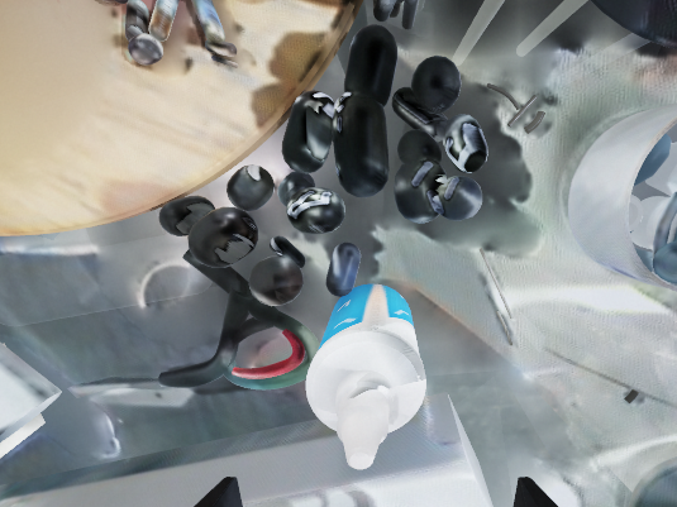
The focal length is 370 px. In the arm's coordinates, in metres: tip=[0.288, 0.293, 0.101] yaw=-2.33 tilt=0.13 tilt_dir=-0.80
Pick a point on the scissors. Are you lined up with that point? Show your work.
Scissors: at (290, 369)
Going straight down, the gripper lands at: (379, 427)
Error right in the picture ≈ -0.050 m
Error up in the picture ≈ -0.016 m (measured in the arm's xy plane; from this camera angle, the point appears above the landing spot)
Picture right, in the arm's axes = (cos(yaw), sin(yaw)) = (cos(-2.33), sin(-2.33)) = (-0.688, -0.725)
Picture up, in the arm's axes = (-sin(yaw), cos(yaw)) = (0.725, -0.688)
Move = error right × picture right + error up × picture up = -0.050 × (-0.688, -0.725) + (-0.016) × (0.725, -0.688) = (0.023, 0.047) m
Goal = tip + move = (0.288, 0.293) + (0.023, 0.047) = (0.311, 0.340) m
Length of the move = √(0.023² + 0.047²) = 0.052 m
Lined up (within 0.02 m)? 0.052 ≥ 0.02, so no
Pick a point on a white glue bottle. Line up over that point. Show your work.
White glue bottle: at (346, 354)
Going straight down, the gripper lands at: (379, 427)
Error right in the picture ≈ -0.011 m
Error up in the picture ≈ 0.024 m
Picture right, in the arm's axes = (cos(yaw), sin(yaw)) = (cos(-2.33), sin(-2.33)) = (-0.688, -0.725)
Picture up, in the arm's axes = (-sin(yaw), cos(yaw)) = (0.725, -0.688)
Move = error right × picture right + error up × picture up = -0.011 × (-0.688, -0.725) + 0.024 × (0.725, -0.688) = (0.025, -0.009) m
Goal = tip + move = (0.288, 0.293) + (0.025, -0.009) = (0.313, 0.284) m
Length of the move = √(0.025² + (-0.009)²) = 0.027 m
Lined up to begin with (within 0.02 m)? 0.027 ≥ 0.02, so no
